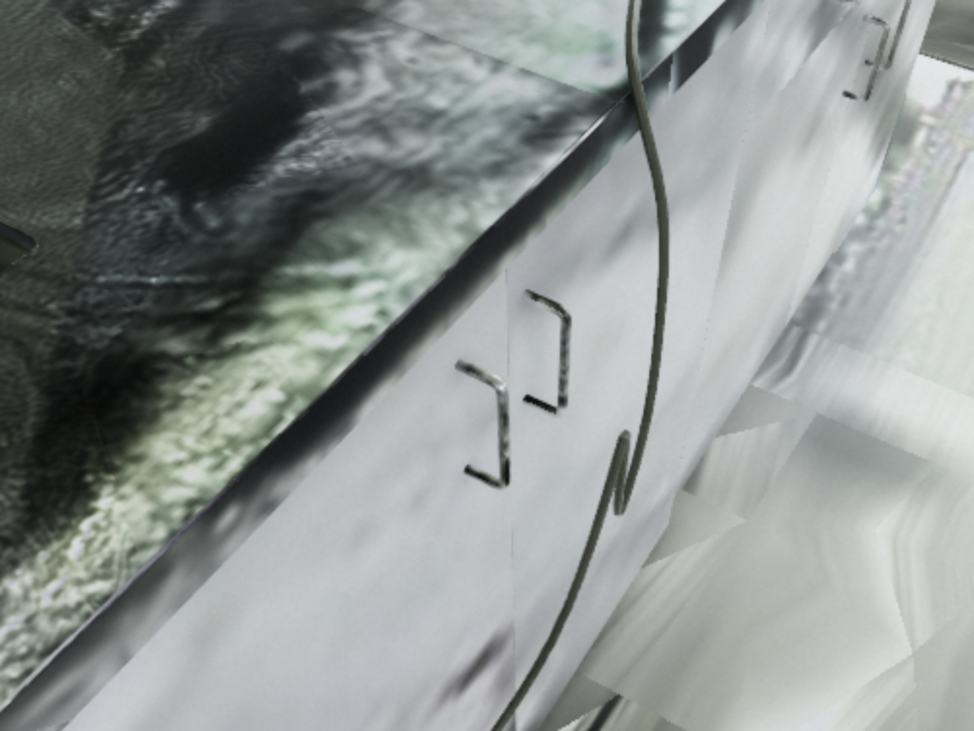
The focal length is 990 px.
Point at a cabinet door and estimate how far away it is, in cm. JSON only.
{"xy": [761, 242], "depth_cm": 120.7}
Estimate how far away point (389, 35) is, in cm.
64.1
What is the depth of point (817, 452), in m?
1.57
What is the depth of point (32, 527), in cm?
39.7
